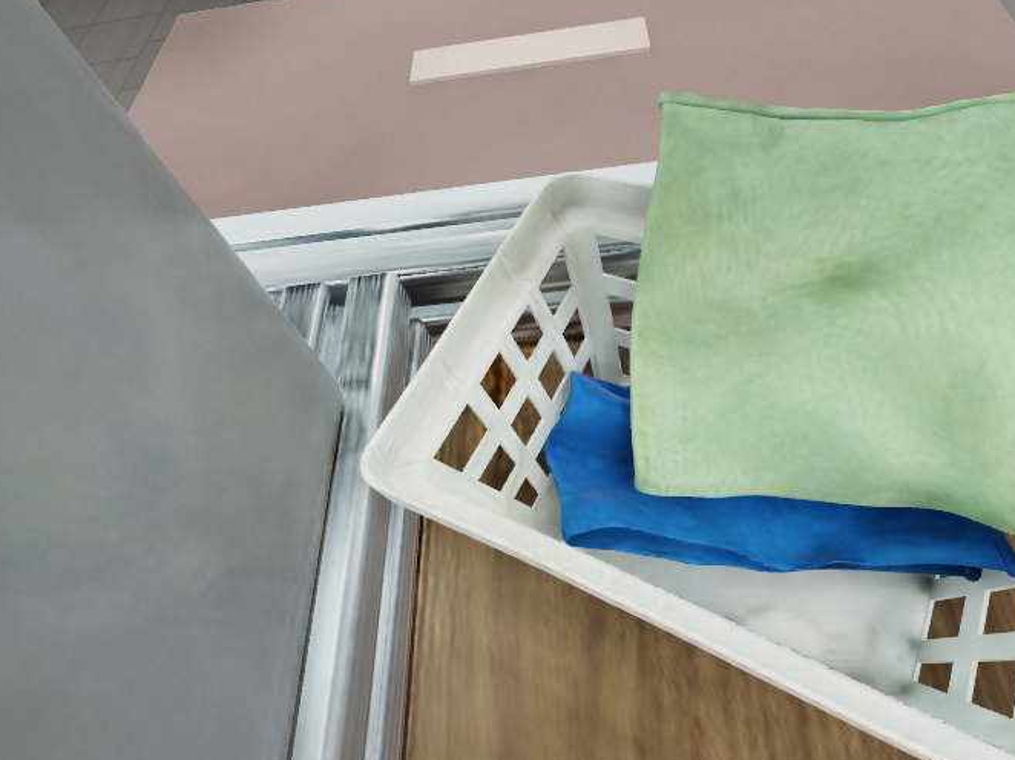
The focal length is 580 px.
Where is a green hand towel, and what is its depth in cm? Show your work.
Pixel: (817, 258)
Edge pixels: (880, 110), (880, 507)
Apparent size = 507 - 110 = 397 px
Physical size ≈ 8.9 cm
Distance = focal length · physical size / apparent size = 580 · 8.9 / 397 = 13.0 cm
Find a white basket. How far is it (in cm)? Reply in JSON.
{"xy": [798, 627], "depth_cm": 15.1}
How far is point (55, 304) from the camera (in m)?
0.075
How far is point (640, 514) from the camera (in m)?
0.151
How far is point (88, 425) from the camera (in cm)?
7.8
